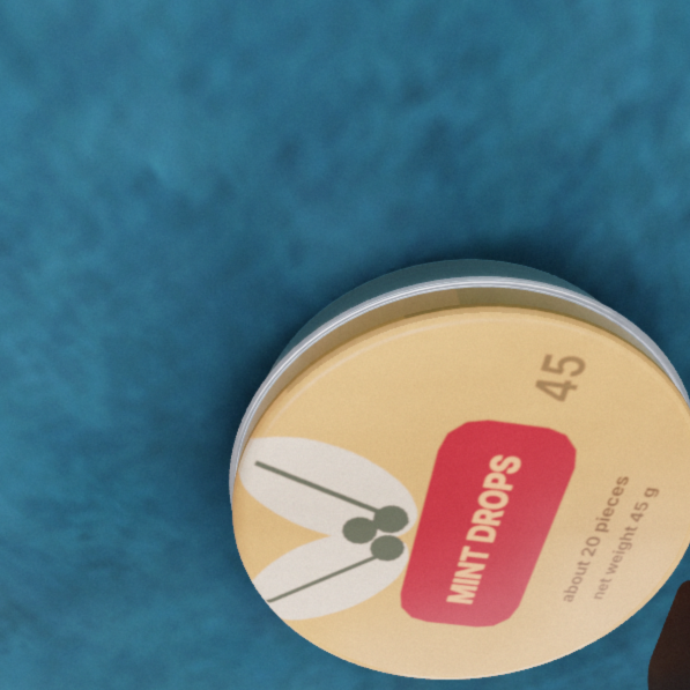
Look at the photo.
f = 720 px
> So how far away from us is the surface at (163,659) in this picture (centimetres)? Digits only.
16.1
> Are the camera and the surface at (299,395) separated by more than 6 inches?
No
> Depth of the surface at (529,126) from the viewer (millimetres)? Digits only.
112
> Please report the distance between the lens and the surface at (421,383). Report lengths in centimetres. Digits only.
10.1
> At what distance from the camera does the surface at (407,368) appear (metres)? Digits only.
0.100
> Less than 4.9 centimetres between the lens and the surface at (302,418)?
No
